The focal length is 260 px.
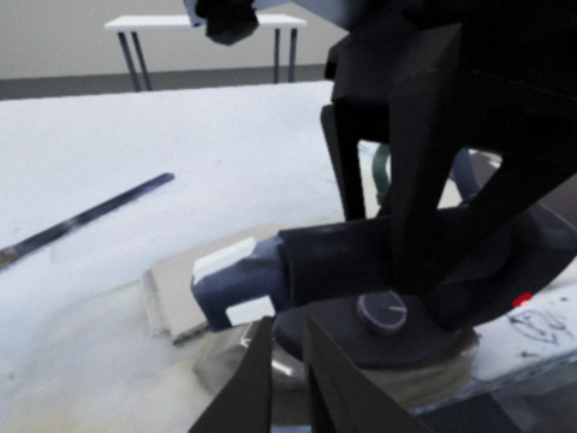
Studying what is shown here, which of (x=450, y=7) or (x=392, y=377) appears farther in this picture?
(x=392, y=377)

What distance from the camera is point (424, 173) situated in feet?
0.259

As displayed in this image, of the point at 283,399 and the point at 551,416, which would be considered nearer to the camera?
the point at 283,399

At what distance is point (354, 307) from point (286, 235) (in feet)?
0.290

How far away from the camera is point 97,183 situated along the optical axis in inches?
12.96

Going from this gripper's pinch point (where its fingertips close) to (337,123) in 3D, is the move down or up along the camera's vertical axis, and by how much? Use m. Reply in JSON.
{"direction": "up", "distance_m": 0.084}

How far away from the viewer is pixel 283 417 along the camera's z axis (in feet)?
0.496

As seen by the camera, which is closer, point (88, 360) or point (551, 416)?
point (88, 360)

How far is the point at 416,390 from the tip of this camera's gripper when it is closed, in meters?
0.112

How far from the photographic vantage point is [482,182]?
375mm

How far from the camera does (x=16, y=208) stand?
0.926ft

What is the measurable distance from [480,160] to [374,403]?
1.569ft

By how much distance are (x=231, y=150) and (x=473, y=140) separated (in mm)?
376

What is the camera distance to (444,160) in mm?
77

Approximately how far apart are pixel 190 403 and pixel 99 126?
1.690ft

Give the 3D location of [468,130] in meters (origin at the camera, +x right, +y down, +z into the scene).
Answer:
(0.047, -0.023, 0.072)

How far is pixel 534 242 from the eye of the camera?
0.117 m

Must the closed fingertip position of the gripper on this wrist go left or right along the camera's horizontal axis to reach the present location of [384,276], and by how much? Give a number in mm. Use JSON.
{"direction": "right", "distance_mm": 39}

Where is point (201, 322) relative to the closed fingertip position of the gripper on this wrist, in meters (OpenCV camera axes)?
(-0.068, 0.041, 0.101)

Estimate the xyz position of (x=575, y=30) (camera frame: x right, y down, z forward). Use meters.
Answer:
(0.083, -0.055, 0.083)

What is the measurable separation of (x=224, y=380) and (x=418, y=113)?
6.86 inches

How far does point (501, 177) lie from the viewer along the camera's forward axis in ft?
0.326

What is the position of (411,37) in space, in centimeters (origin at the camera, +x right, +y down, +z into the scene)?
(3.7, -5.5, 8.2)

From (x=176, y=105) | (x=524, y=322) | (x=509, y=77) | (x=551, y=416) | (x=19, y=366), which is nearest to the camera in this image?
(x=509, y=77)

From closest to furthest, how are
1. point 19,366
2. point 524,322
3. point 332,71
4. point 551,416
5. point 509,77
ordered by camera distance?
point 509,77, point 332,71, point 19,366, point 524,322, point 551,416

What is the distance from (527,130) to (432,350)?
0.409ft

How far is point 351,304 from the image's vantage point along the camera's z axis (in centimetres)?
16.8
